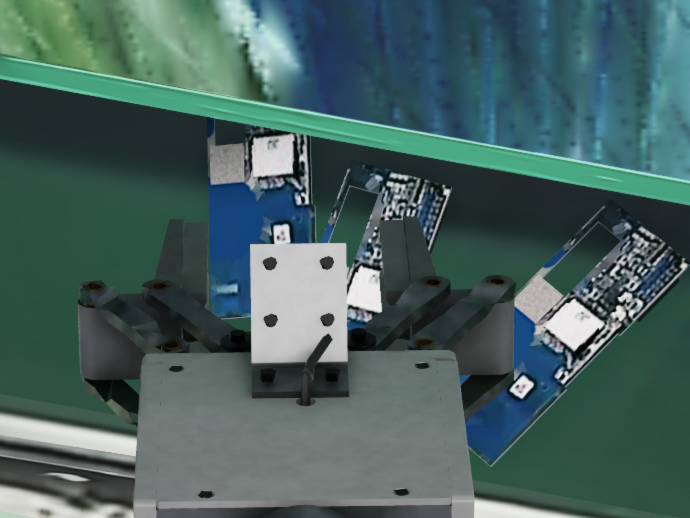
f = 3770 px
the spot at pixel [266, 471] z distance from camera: 1.004 m
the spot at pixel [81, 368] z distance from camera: 1.133 m
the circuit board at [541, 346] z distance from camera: 1.269 m
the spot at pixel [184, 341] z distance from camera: 1.089 m
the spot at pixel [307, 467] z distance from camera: 1.006 m
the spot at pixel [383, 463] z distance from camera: 1.008 m
